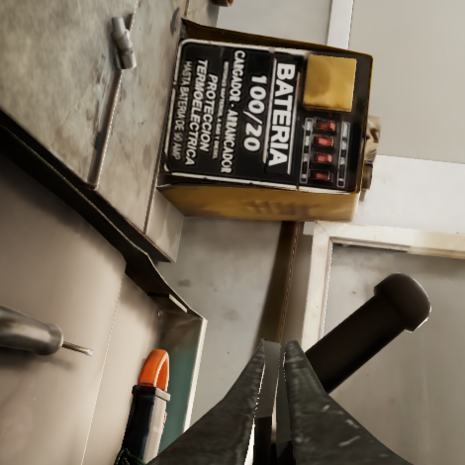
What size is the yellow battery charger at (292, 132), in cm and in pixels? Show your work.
True size ≈ 26.8 cm
Edge pixels: (168, 114), (365, 143)
Size in the image = √((365 − 168)² + (143 − 114)²) = 199 px
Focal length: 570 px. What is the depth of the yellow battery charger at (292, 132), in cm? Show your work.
Distance from the camera = focal length × true size ÷ size in the image = 570 × 26.8 ÷ 199 = 76.8 cm
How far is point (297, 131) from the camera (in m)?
0.767
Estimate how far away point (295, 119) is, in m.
0.769
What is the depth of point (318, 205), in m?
0.817
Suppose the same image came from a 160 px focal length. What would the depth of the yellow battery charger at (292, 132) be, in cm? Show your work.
Distance from the camera = focal length × true size ÷ size in the image = 160 × 26.8 ÷ 199 = 21.5 cm
